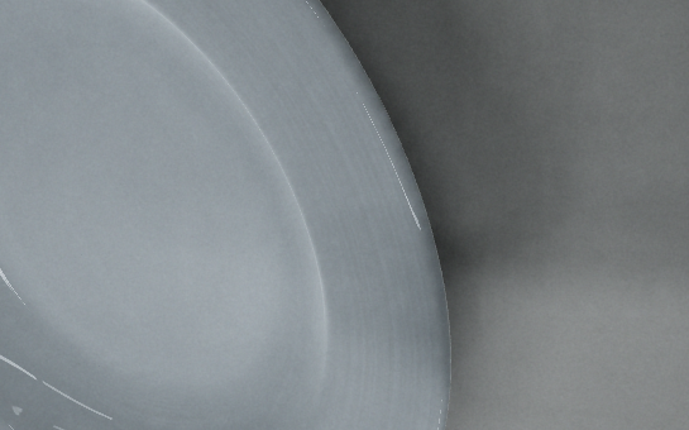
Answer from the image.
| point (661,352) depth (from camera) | 16.3 cm |
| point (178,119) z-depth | 18.5 cm |
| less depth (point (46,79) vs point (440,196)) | point (440,196) |
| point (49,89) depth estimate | 19.9 cm |
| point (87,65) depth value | 19.1 cm |
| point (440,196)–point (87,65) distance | 9.2 cm |
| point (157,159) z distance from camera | 19.2 cm |
